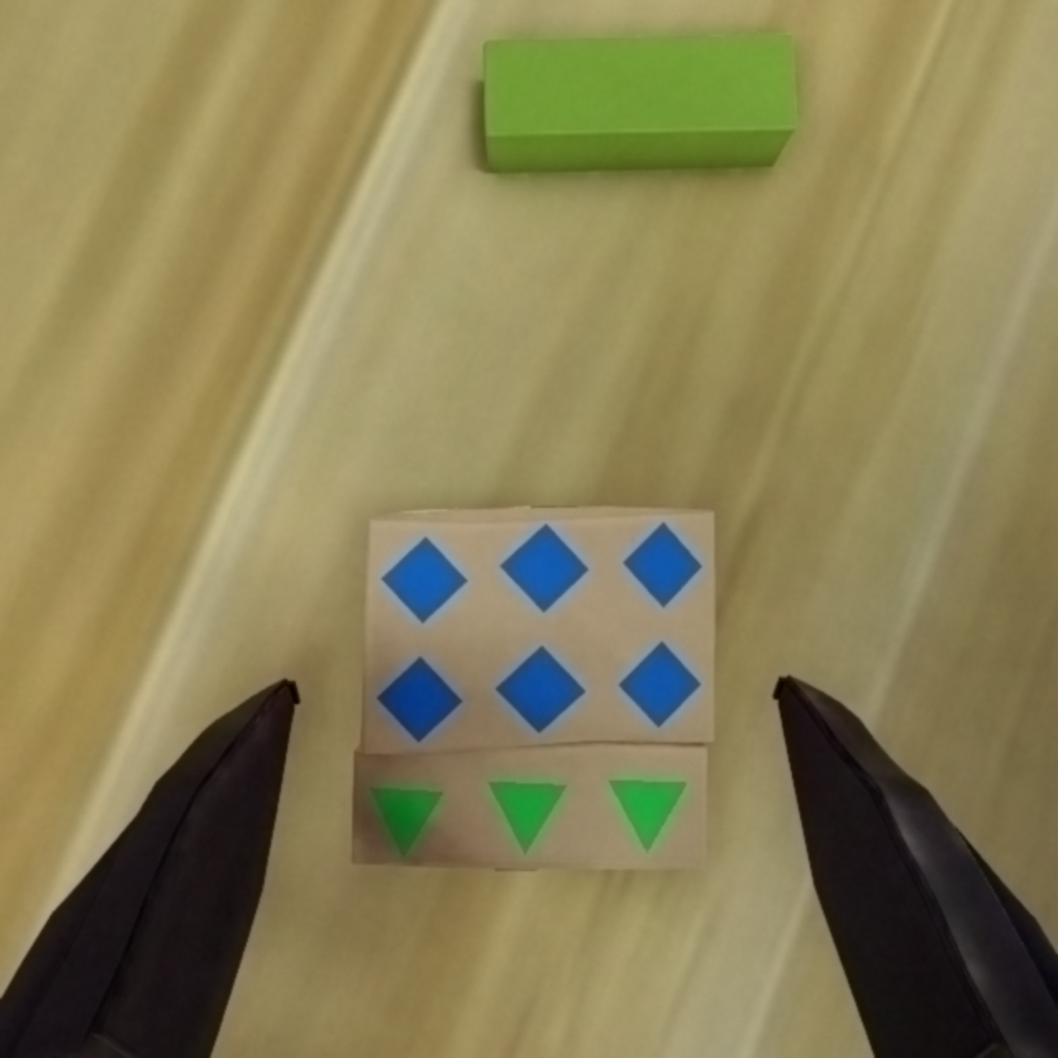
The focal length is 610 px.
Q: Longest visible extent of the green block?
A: roughly 7.3 centimetres
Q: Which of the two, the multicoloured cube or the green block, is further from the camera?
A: the green block
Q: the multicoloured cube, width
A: roughly 5.4 centimetres
